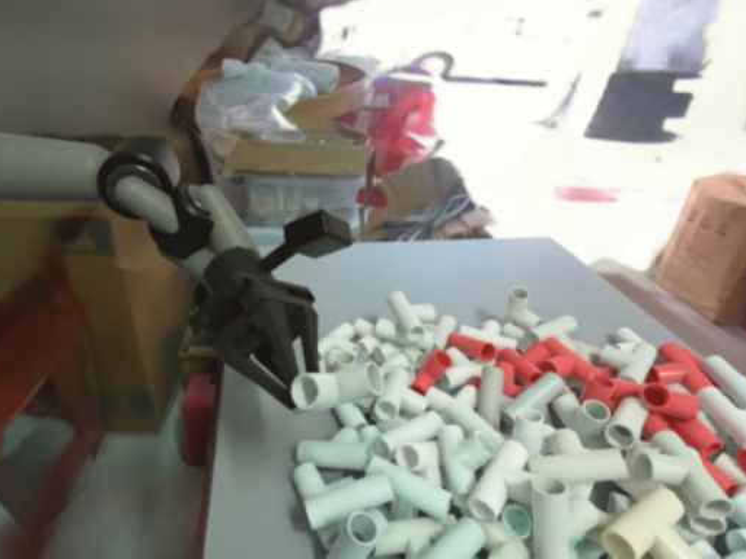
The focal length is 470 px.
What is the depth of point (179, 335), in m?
1.494
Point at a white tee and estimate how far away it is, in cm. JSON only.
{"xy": [370, 379], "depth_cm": 34.3}
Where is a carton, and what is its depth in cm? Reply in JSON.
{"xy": [730, 216], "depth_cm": 166.4}
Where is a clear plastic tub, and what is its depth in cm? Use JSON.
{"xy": [281, 187], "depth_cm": 127.3}
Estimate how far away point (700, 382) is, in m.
0.520
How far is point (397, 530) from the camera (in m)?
0.387
